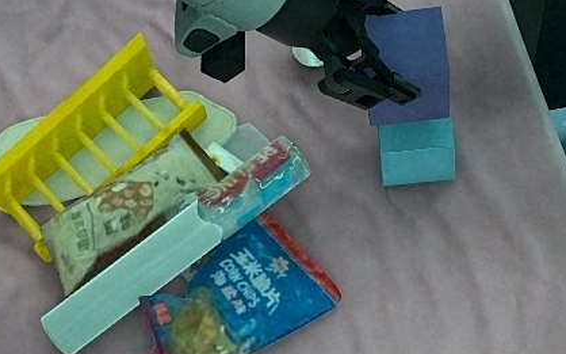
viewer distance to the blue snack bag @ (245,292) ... 0.871 m.
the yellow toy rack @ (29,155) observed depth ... 0.914 m.
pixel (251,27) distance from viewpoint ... 0.701 m.
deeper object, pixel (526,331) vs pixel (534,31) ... Pixel (534,31).
